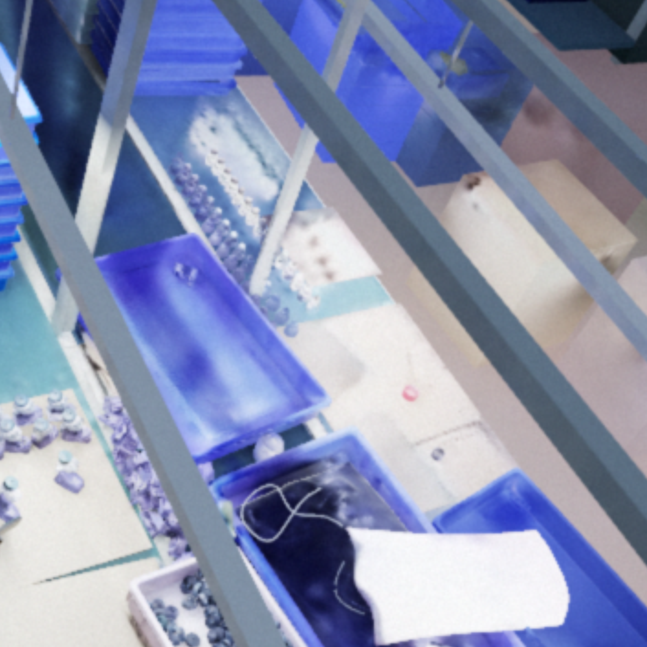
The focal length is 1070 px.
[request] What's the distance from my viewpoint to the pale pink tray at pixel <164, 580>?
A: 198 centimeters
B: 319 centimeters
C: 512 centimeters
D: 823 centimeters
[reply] A
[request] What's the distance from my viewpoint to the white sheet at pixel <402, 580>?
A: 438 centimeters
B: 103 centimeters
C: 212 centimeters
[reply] C
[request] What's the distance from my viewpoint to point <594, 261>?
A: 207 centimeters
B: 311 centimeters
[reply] A
